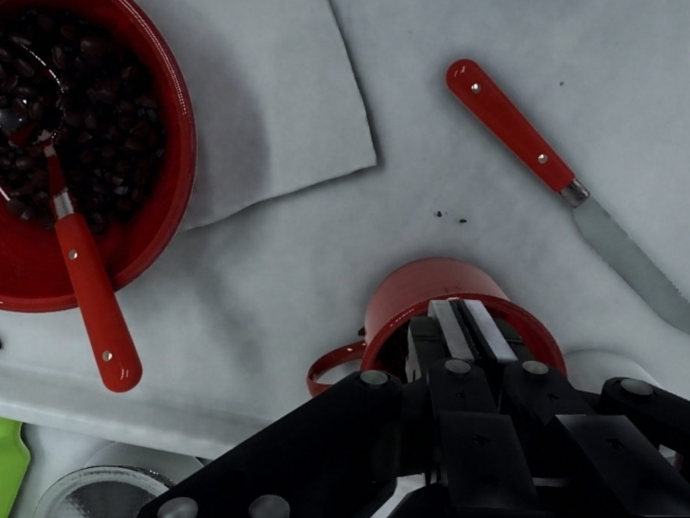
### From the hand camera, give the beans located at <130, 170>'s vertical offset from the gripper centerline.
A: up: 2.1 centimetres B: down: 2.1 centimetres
A

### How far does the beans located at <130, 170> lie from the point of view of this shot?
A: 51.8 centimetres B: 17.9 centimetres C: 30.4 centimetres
C

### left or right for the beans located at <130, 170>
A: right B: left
B

